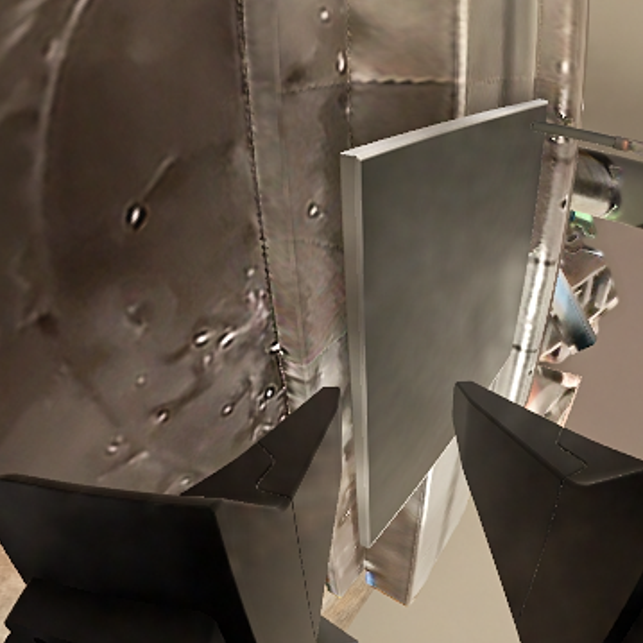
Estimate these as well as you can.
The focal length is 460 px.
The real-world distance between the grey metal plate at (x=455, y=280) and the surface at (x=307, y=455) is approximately 0.07 m.
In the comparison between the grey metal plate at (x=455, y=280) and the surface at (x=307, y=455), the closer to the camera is the surface at (x=307, y=455).
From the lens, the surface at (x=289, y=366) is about 0.16 m away.
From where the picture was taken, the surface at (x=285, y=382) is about 0.16 m away.
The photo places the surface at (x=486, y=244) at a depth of 0.13 m.
